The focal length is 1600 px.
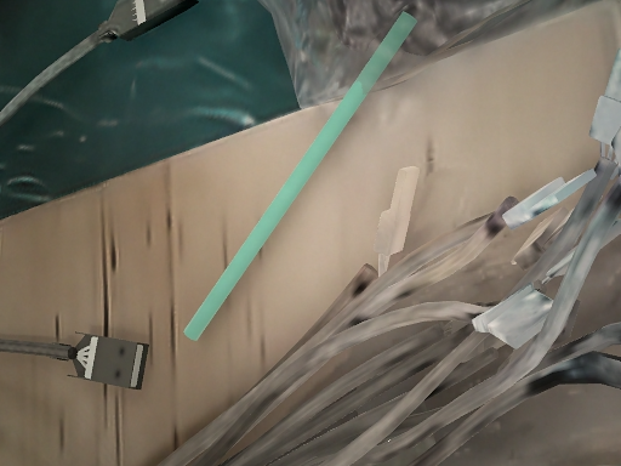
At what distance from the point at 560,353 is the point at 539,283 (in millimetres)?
15

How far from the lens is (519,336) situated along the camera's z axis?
0.297 m

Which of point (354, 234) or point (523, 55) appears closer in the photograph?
point (523, 55)

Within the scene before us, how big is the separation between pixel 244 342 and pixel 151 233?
4.9cm

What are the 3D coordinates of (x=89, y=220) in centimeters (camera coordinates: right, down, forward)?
(-6.1, -0.4, 44.5)

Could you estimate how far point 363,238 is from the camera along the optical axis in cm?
37.4

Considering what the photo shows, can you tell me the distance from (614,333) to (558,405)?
0.032 metres

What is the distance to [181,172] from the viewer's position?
16.63 inches

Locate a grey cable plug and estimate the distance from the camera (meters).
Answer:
(112, 357), 0.420 meters

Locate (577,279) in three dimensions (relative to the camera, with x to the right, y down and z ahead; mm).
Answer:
(48, 8, 287)

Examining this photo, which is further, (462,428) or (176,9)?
(176,9)

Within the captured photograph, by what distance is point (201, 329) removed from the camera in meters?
0.402

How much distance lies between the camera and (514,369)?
12.00 inches

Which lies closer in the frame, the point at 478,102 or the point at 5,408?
the point at 478,102

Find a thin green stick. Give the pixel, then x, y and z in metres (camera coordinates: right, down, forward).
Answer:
[221,285], at (-0.022, 0.013, 0.397)

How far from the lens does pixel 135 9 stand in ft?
1.462

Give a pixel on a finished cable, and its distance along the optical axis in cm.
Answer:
(129, 26), 44.6 cm

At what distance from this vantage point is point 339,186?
383 mm

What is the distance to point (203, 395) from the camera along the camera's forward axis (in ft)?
1.318

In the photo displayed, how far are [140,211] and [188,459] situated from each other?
7.7cm
